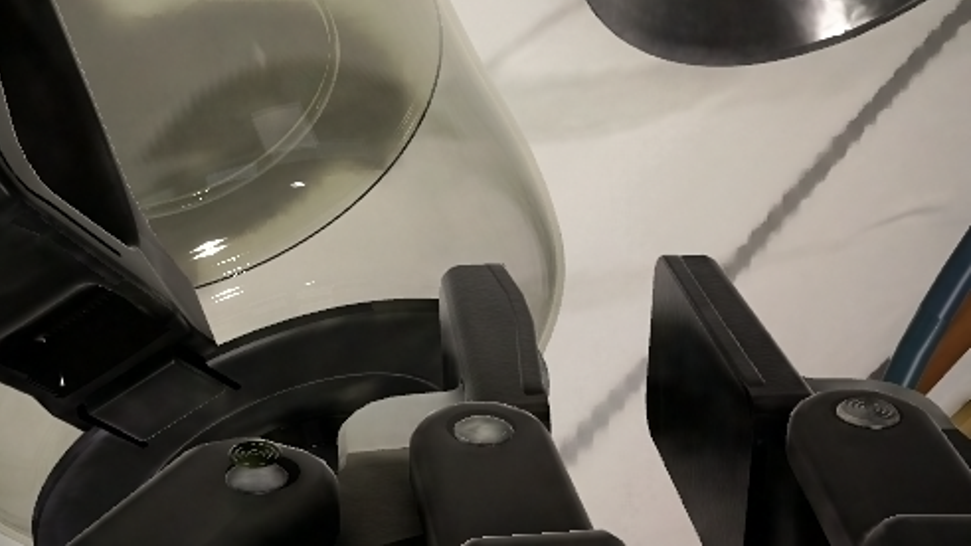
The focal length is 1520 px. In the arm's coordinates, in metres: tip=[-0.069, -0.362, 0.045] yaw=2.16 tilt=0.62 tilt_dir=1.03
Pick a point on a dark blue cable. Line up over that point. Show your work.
Dark blue cable: pixel (938, 301)
Spot straight below the gripper: above the image
Offset right in the image ≈ 0.156 m
Offset up in the image ≈ -0.167 m
Image right, in the arm's axes = (cos(yaw), sin(yaw)) = (cos(2.16), sin(2.16)) = (-0.556, 0.831)
Image up, in the arm's axes = (-sin(yaw), cos(yaw)) = (-0.831, -0.556)
Move = offset right × image right + offset up × image up = 0.156 × (-0.556, 0.831) + (-0.167) × (-0.831, -0.556) = (0.052, 0.222) m
Target = tip + move = (-0.069, -0.362) + (0.052, 0.222) = (-0.017, -0.140) m
Distance to move = √(0.052² + 0.222²) = 0.228 m
Lined up before moving (within 0.02 m)? 0.228 ≥ 0.02, so no
